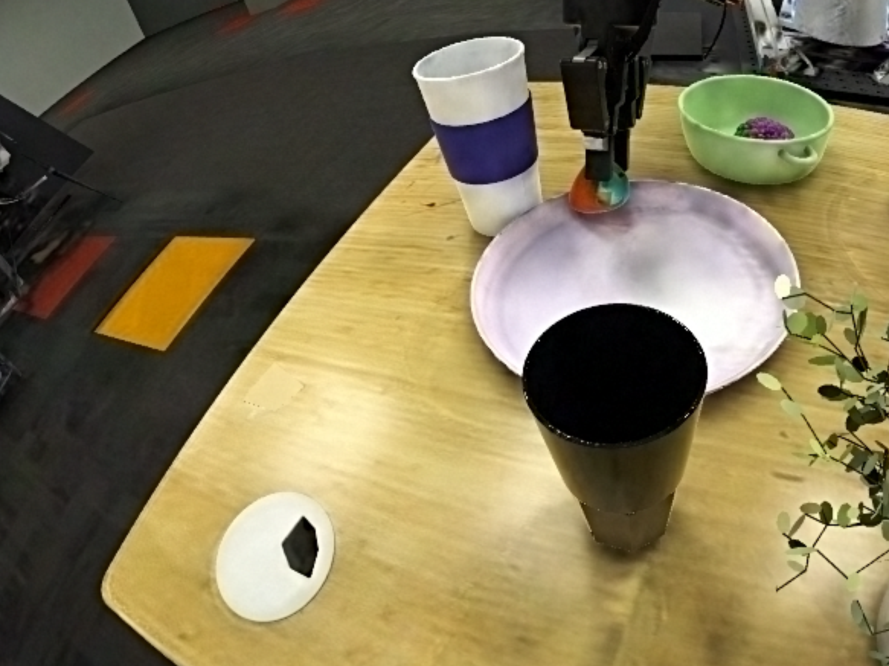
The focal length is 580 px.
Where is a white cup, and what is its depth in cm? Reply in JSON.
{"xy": [499, 99], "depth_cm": 39.7}
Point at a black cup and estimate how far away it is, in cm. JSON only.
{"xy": [630, 404], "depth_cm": 29.1}
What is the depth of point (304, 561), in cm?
34.1
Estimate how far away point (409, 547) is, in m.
0.34
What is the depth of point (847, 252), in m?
0.42
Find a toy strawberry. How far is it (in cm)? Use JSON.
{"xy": [600, 194], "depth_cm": 45.1}
